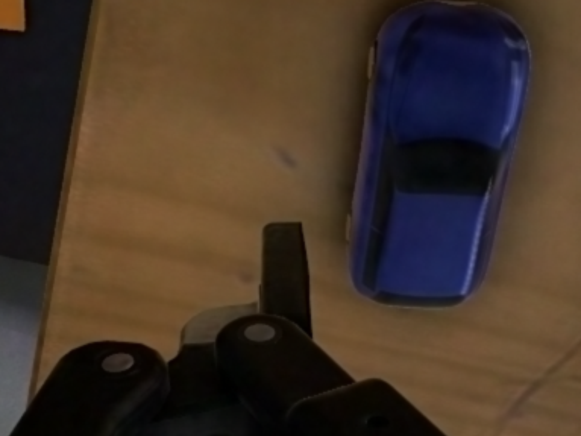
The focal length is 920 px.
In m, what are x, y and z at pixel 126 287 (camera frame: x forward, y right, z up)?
(0.232, -0.042, -0.018)

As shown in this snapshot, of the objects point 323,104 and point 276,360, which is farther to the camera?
point 323,104

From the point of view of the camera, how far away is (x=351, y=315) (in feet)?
0.783

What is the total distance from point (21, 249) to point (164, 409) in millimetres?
780

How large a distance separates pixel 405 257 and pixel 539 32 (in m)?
0.056

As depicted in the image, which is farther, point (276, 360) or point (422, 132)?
point (422, 132)

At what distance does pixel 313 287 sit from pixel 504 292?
49mm

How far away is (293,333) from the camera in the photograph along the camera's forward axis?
120 mm

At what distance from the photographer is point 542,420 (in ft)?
0.855

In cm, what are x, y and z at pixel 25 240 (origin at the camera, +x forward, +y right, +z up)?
(85.4, -24.7, -2.1)

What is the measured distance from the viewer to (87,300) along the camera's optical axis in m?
0.233

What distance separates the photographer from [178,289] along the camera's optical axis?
0.763 feet

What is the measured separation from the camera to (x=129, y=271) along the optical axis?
229mm

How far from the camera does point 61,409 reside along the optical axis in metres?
0.106

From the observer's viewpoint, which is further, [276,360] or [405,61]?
[405,61]

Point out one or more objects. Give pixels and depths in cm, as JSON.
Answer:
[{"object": "blue toy car", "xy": [395, 218], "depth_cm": 19.6}]

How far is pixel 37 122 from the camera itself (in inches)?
31.17

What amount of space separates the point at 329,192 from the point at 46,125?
619 millimetres
